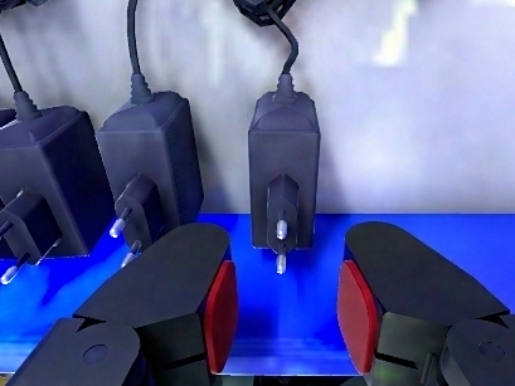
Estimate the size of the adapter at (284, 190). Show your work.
True span ~ 9.1 cm
Endpoints: (284, 74), (284, 270)
Apparent span = 270 - 74 = 196 px
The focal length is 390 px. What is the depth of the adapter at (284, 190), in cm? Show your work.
Depth = focal length * true span / apparent span = 390 * 9.1 / 196 = 18.1 cm
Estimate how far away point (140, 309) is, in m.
0.11
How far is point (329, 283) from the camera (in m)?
0.20
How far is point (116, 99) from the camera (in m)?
0.22
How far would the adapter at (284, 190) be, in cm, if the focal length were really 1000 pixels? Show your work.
Depth = focal length * true span / apparent span = 1000 * 9.1 / 196 = 46.4 cm
